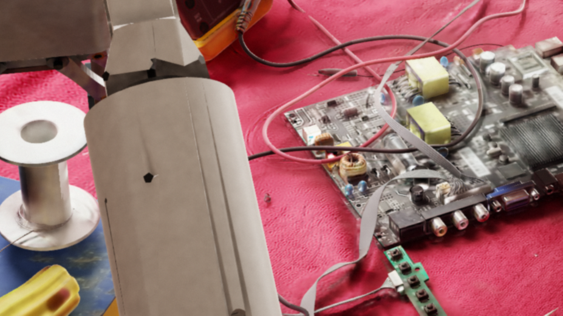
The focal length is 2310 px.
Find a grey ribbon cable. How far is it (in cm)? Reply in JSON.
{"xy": [371, 215], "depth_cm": 136.5}
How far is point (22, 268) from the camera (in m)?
1.149
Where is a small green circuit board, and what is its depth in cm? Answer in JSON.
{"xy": [406, 271], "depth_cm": 133.0}
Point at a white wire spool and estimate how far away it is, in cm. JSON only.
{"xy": [56, 135], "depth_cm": 113.8}
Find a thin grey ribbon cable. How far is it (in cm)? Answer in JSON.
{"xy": [446, 165], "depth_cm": 138.6}
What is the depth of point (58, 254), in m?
1.157
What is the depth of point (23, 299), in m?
1.090
